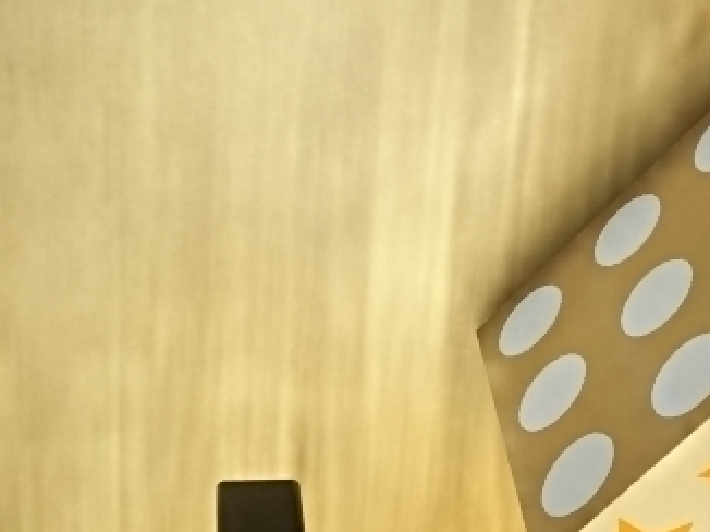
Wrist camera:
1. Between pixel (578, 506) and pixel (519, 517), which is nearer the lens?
Pixel (578, 506).
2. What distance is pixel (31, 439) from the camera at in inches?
Roughly 13.5 inches.
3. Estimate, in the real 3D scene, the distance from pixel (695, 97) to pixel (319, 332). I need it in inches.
Roughly 3.0 inches.
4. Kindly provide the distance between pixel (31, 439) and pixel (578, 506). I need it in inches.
Roughly 4.4 inches.
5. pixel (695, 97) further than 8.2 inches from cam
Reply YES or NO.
YES.
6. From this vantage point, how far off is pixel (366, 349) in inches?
Roughly 13.4 inches.
